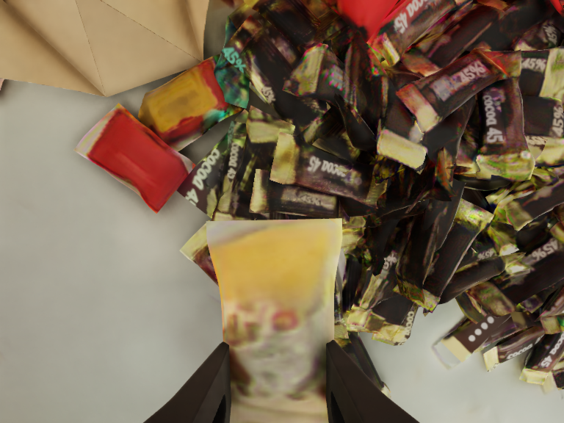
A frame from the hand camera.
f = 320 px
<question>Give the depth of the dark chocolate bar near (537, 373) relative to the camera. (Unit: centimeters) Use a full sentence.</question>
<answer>The camera sees the dark chocolate bar near (537, 373) at a depth of 23.7 centimeters.</answer>
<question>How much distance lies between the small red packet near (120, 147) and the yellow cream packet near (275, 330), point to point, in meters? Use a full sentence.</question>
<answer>distance from the small red packet near (120, 147) to the yellow cream packet near (275, 330) is roughly 0.148 meters</answer>
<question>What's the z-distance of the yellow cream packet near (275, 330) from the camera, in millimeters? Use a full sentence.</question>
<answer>From the viewpoint of this photo, the yellow cream packet near (275, 330) is 93 millimeters away.</answer>
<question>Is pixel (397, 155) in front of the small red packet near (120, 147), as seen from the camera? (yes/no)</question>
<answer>yes</answer>
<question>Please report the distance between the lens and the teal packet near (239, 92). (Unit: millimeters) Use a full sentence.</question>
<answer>Looking through the camera, the teal packet near (239, 92) is about 188 millimeters away.</answer>
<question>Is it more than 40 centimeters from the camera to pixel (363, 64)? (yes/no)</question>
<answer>no</answer>
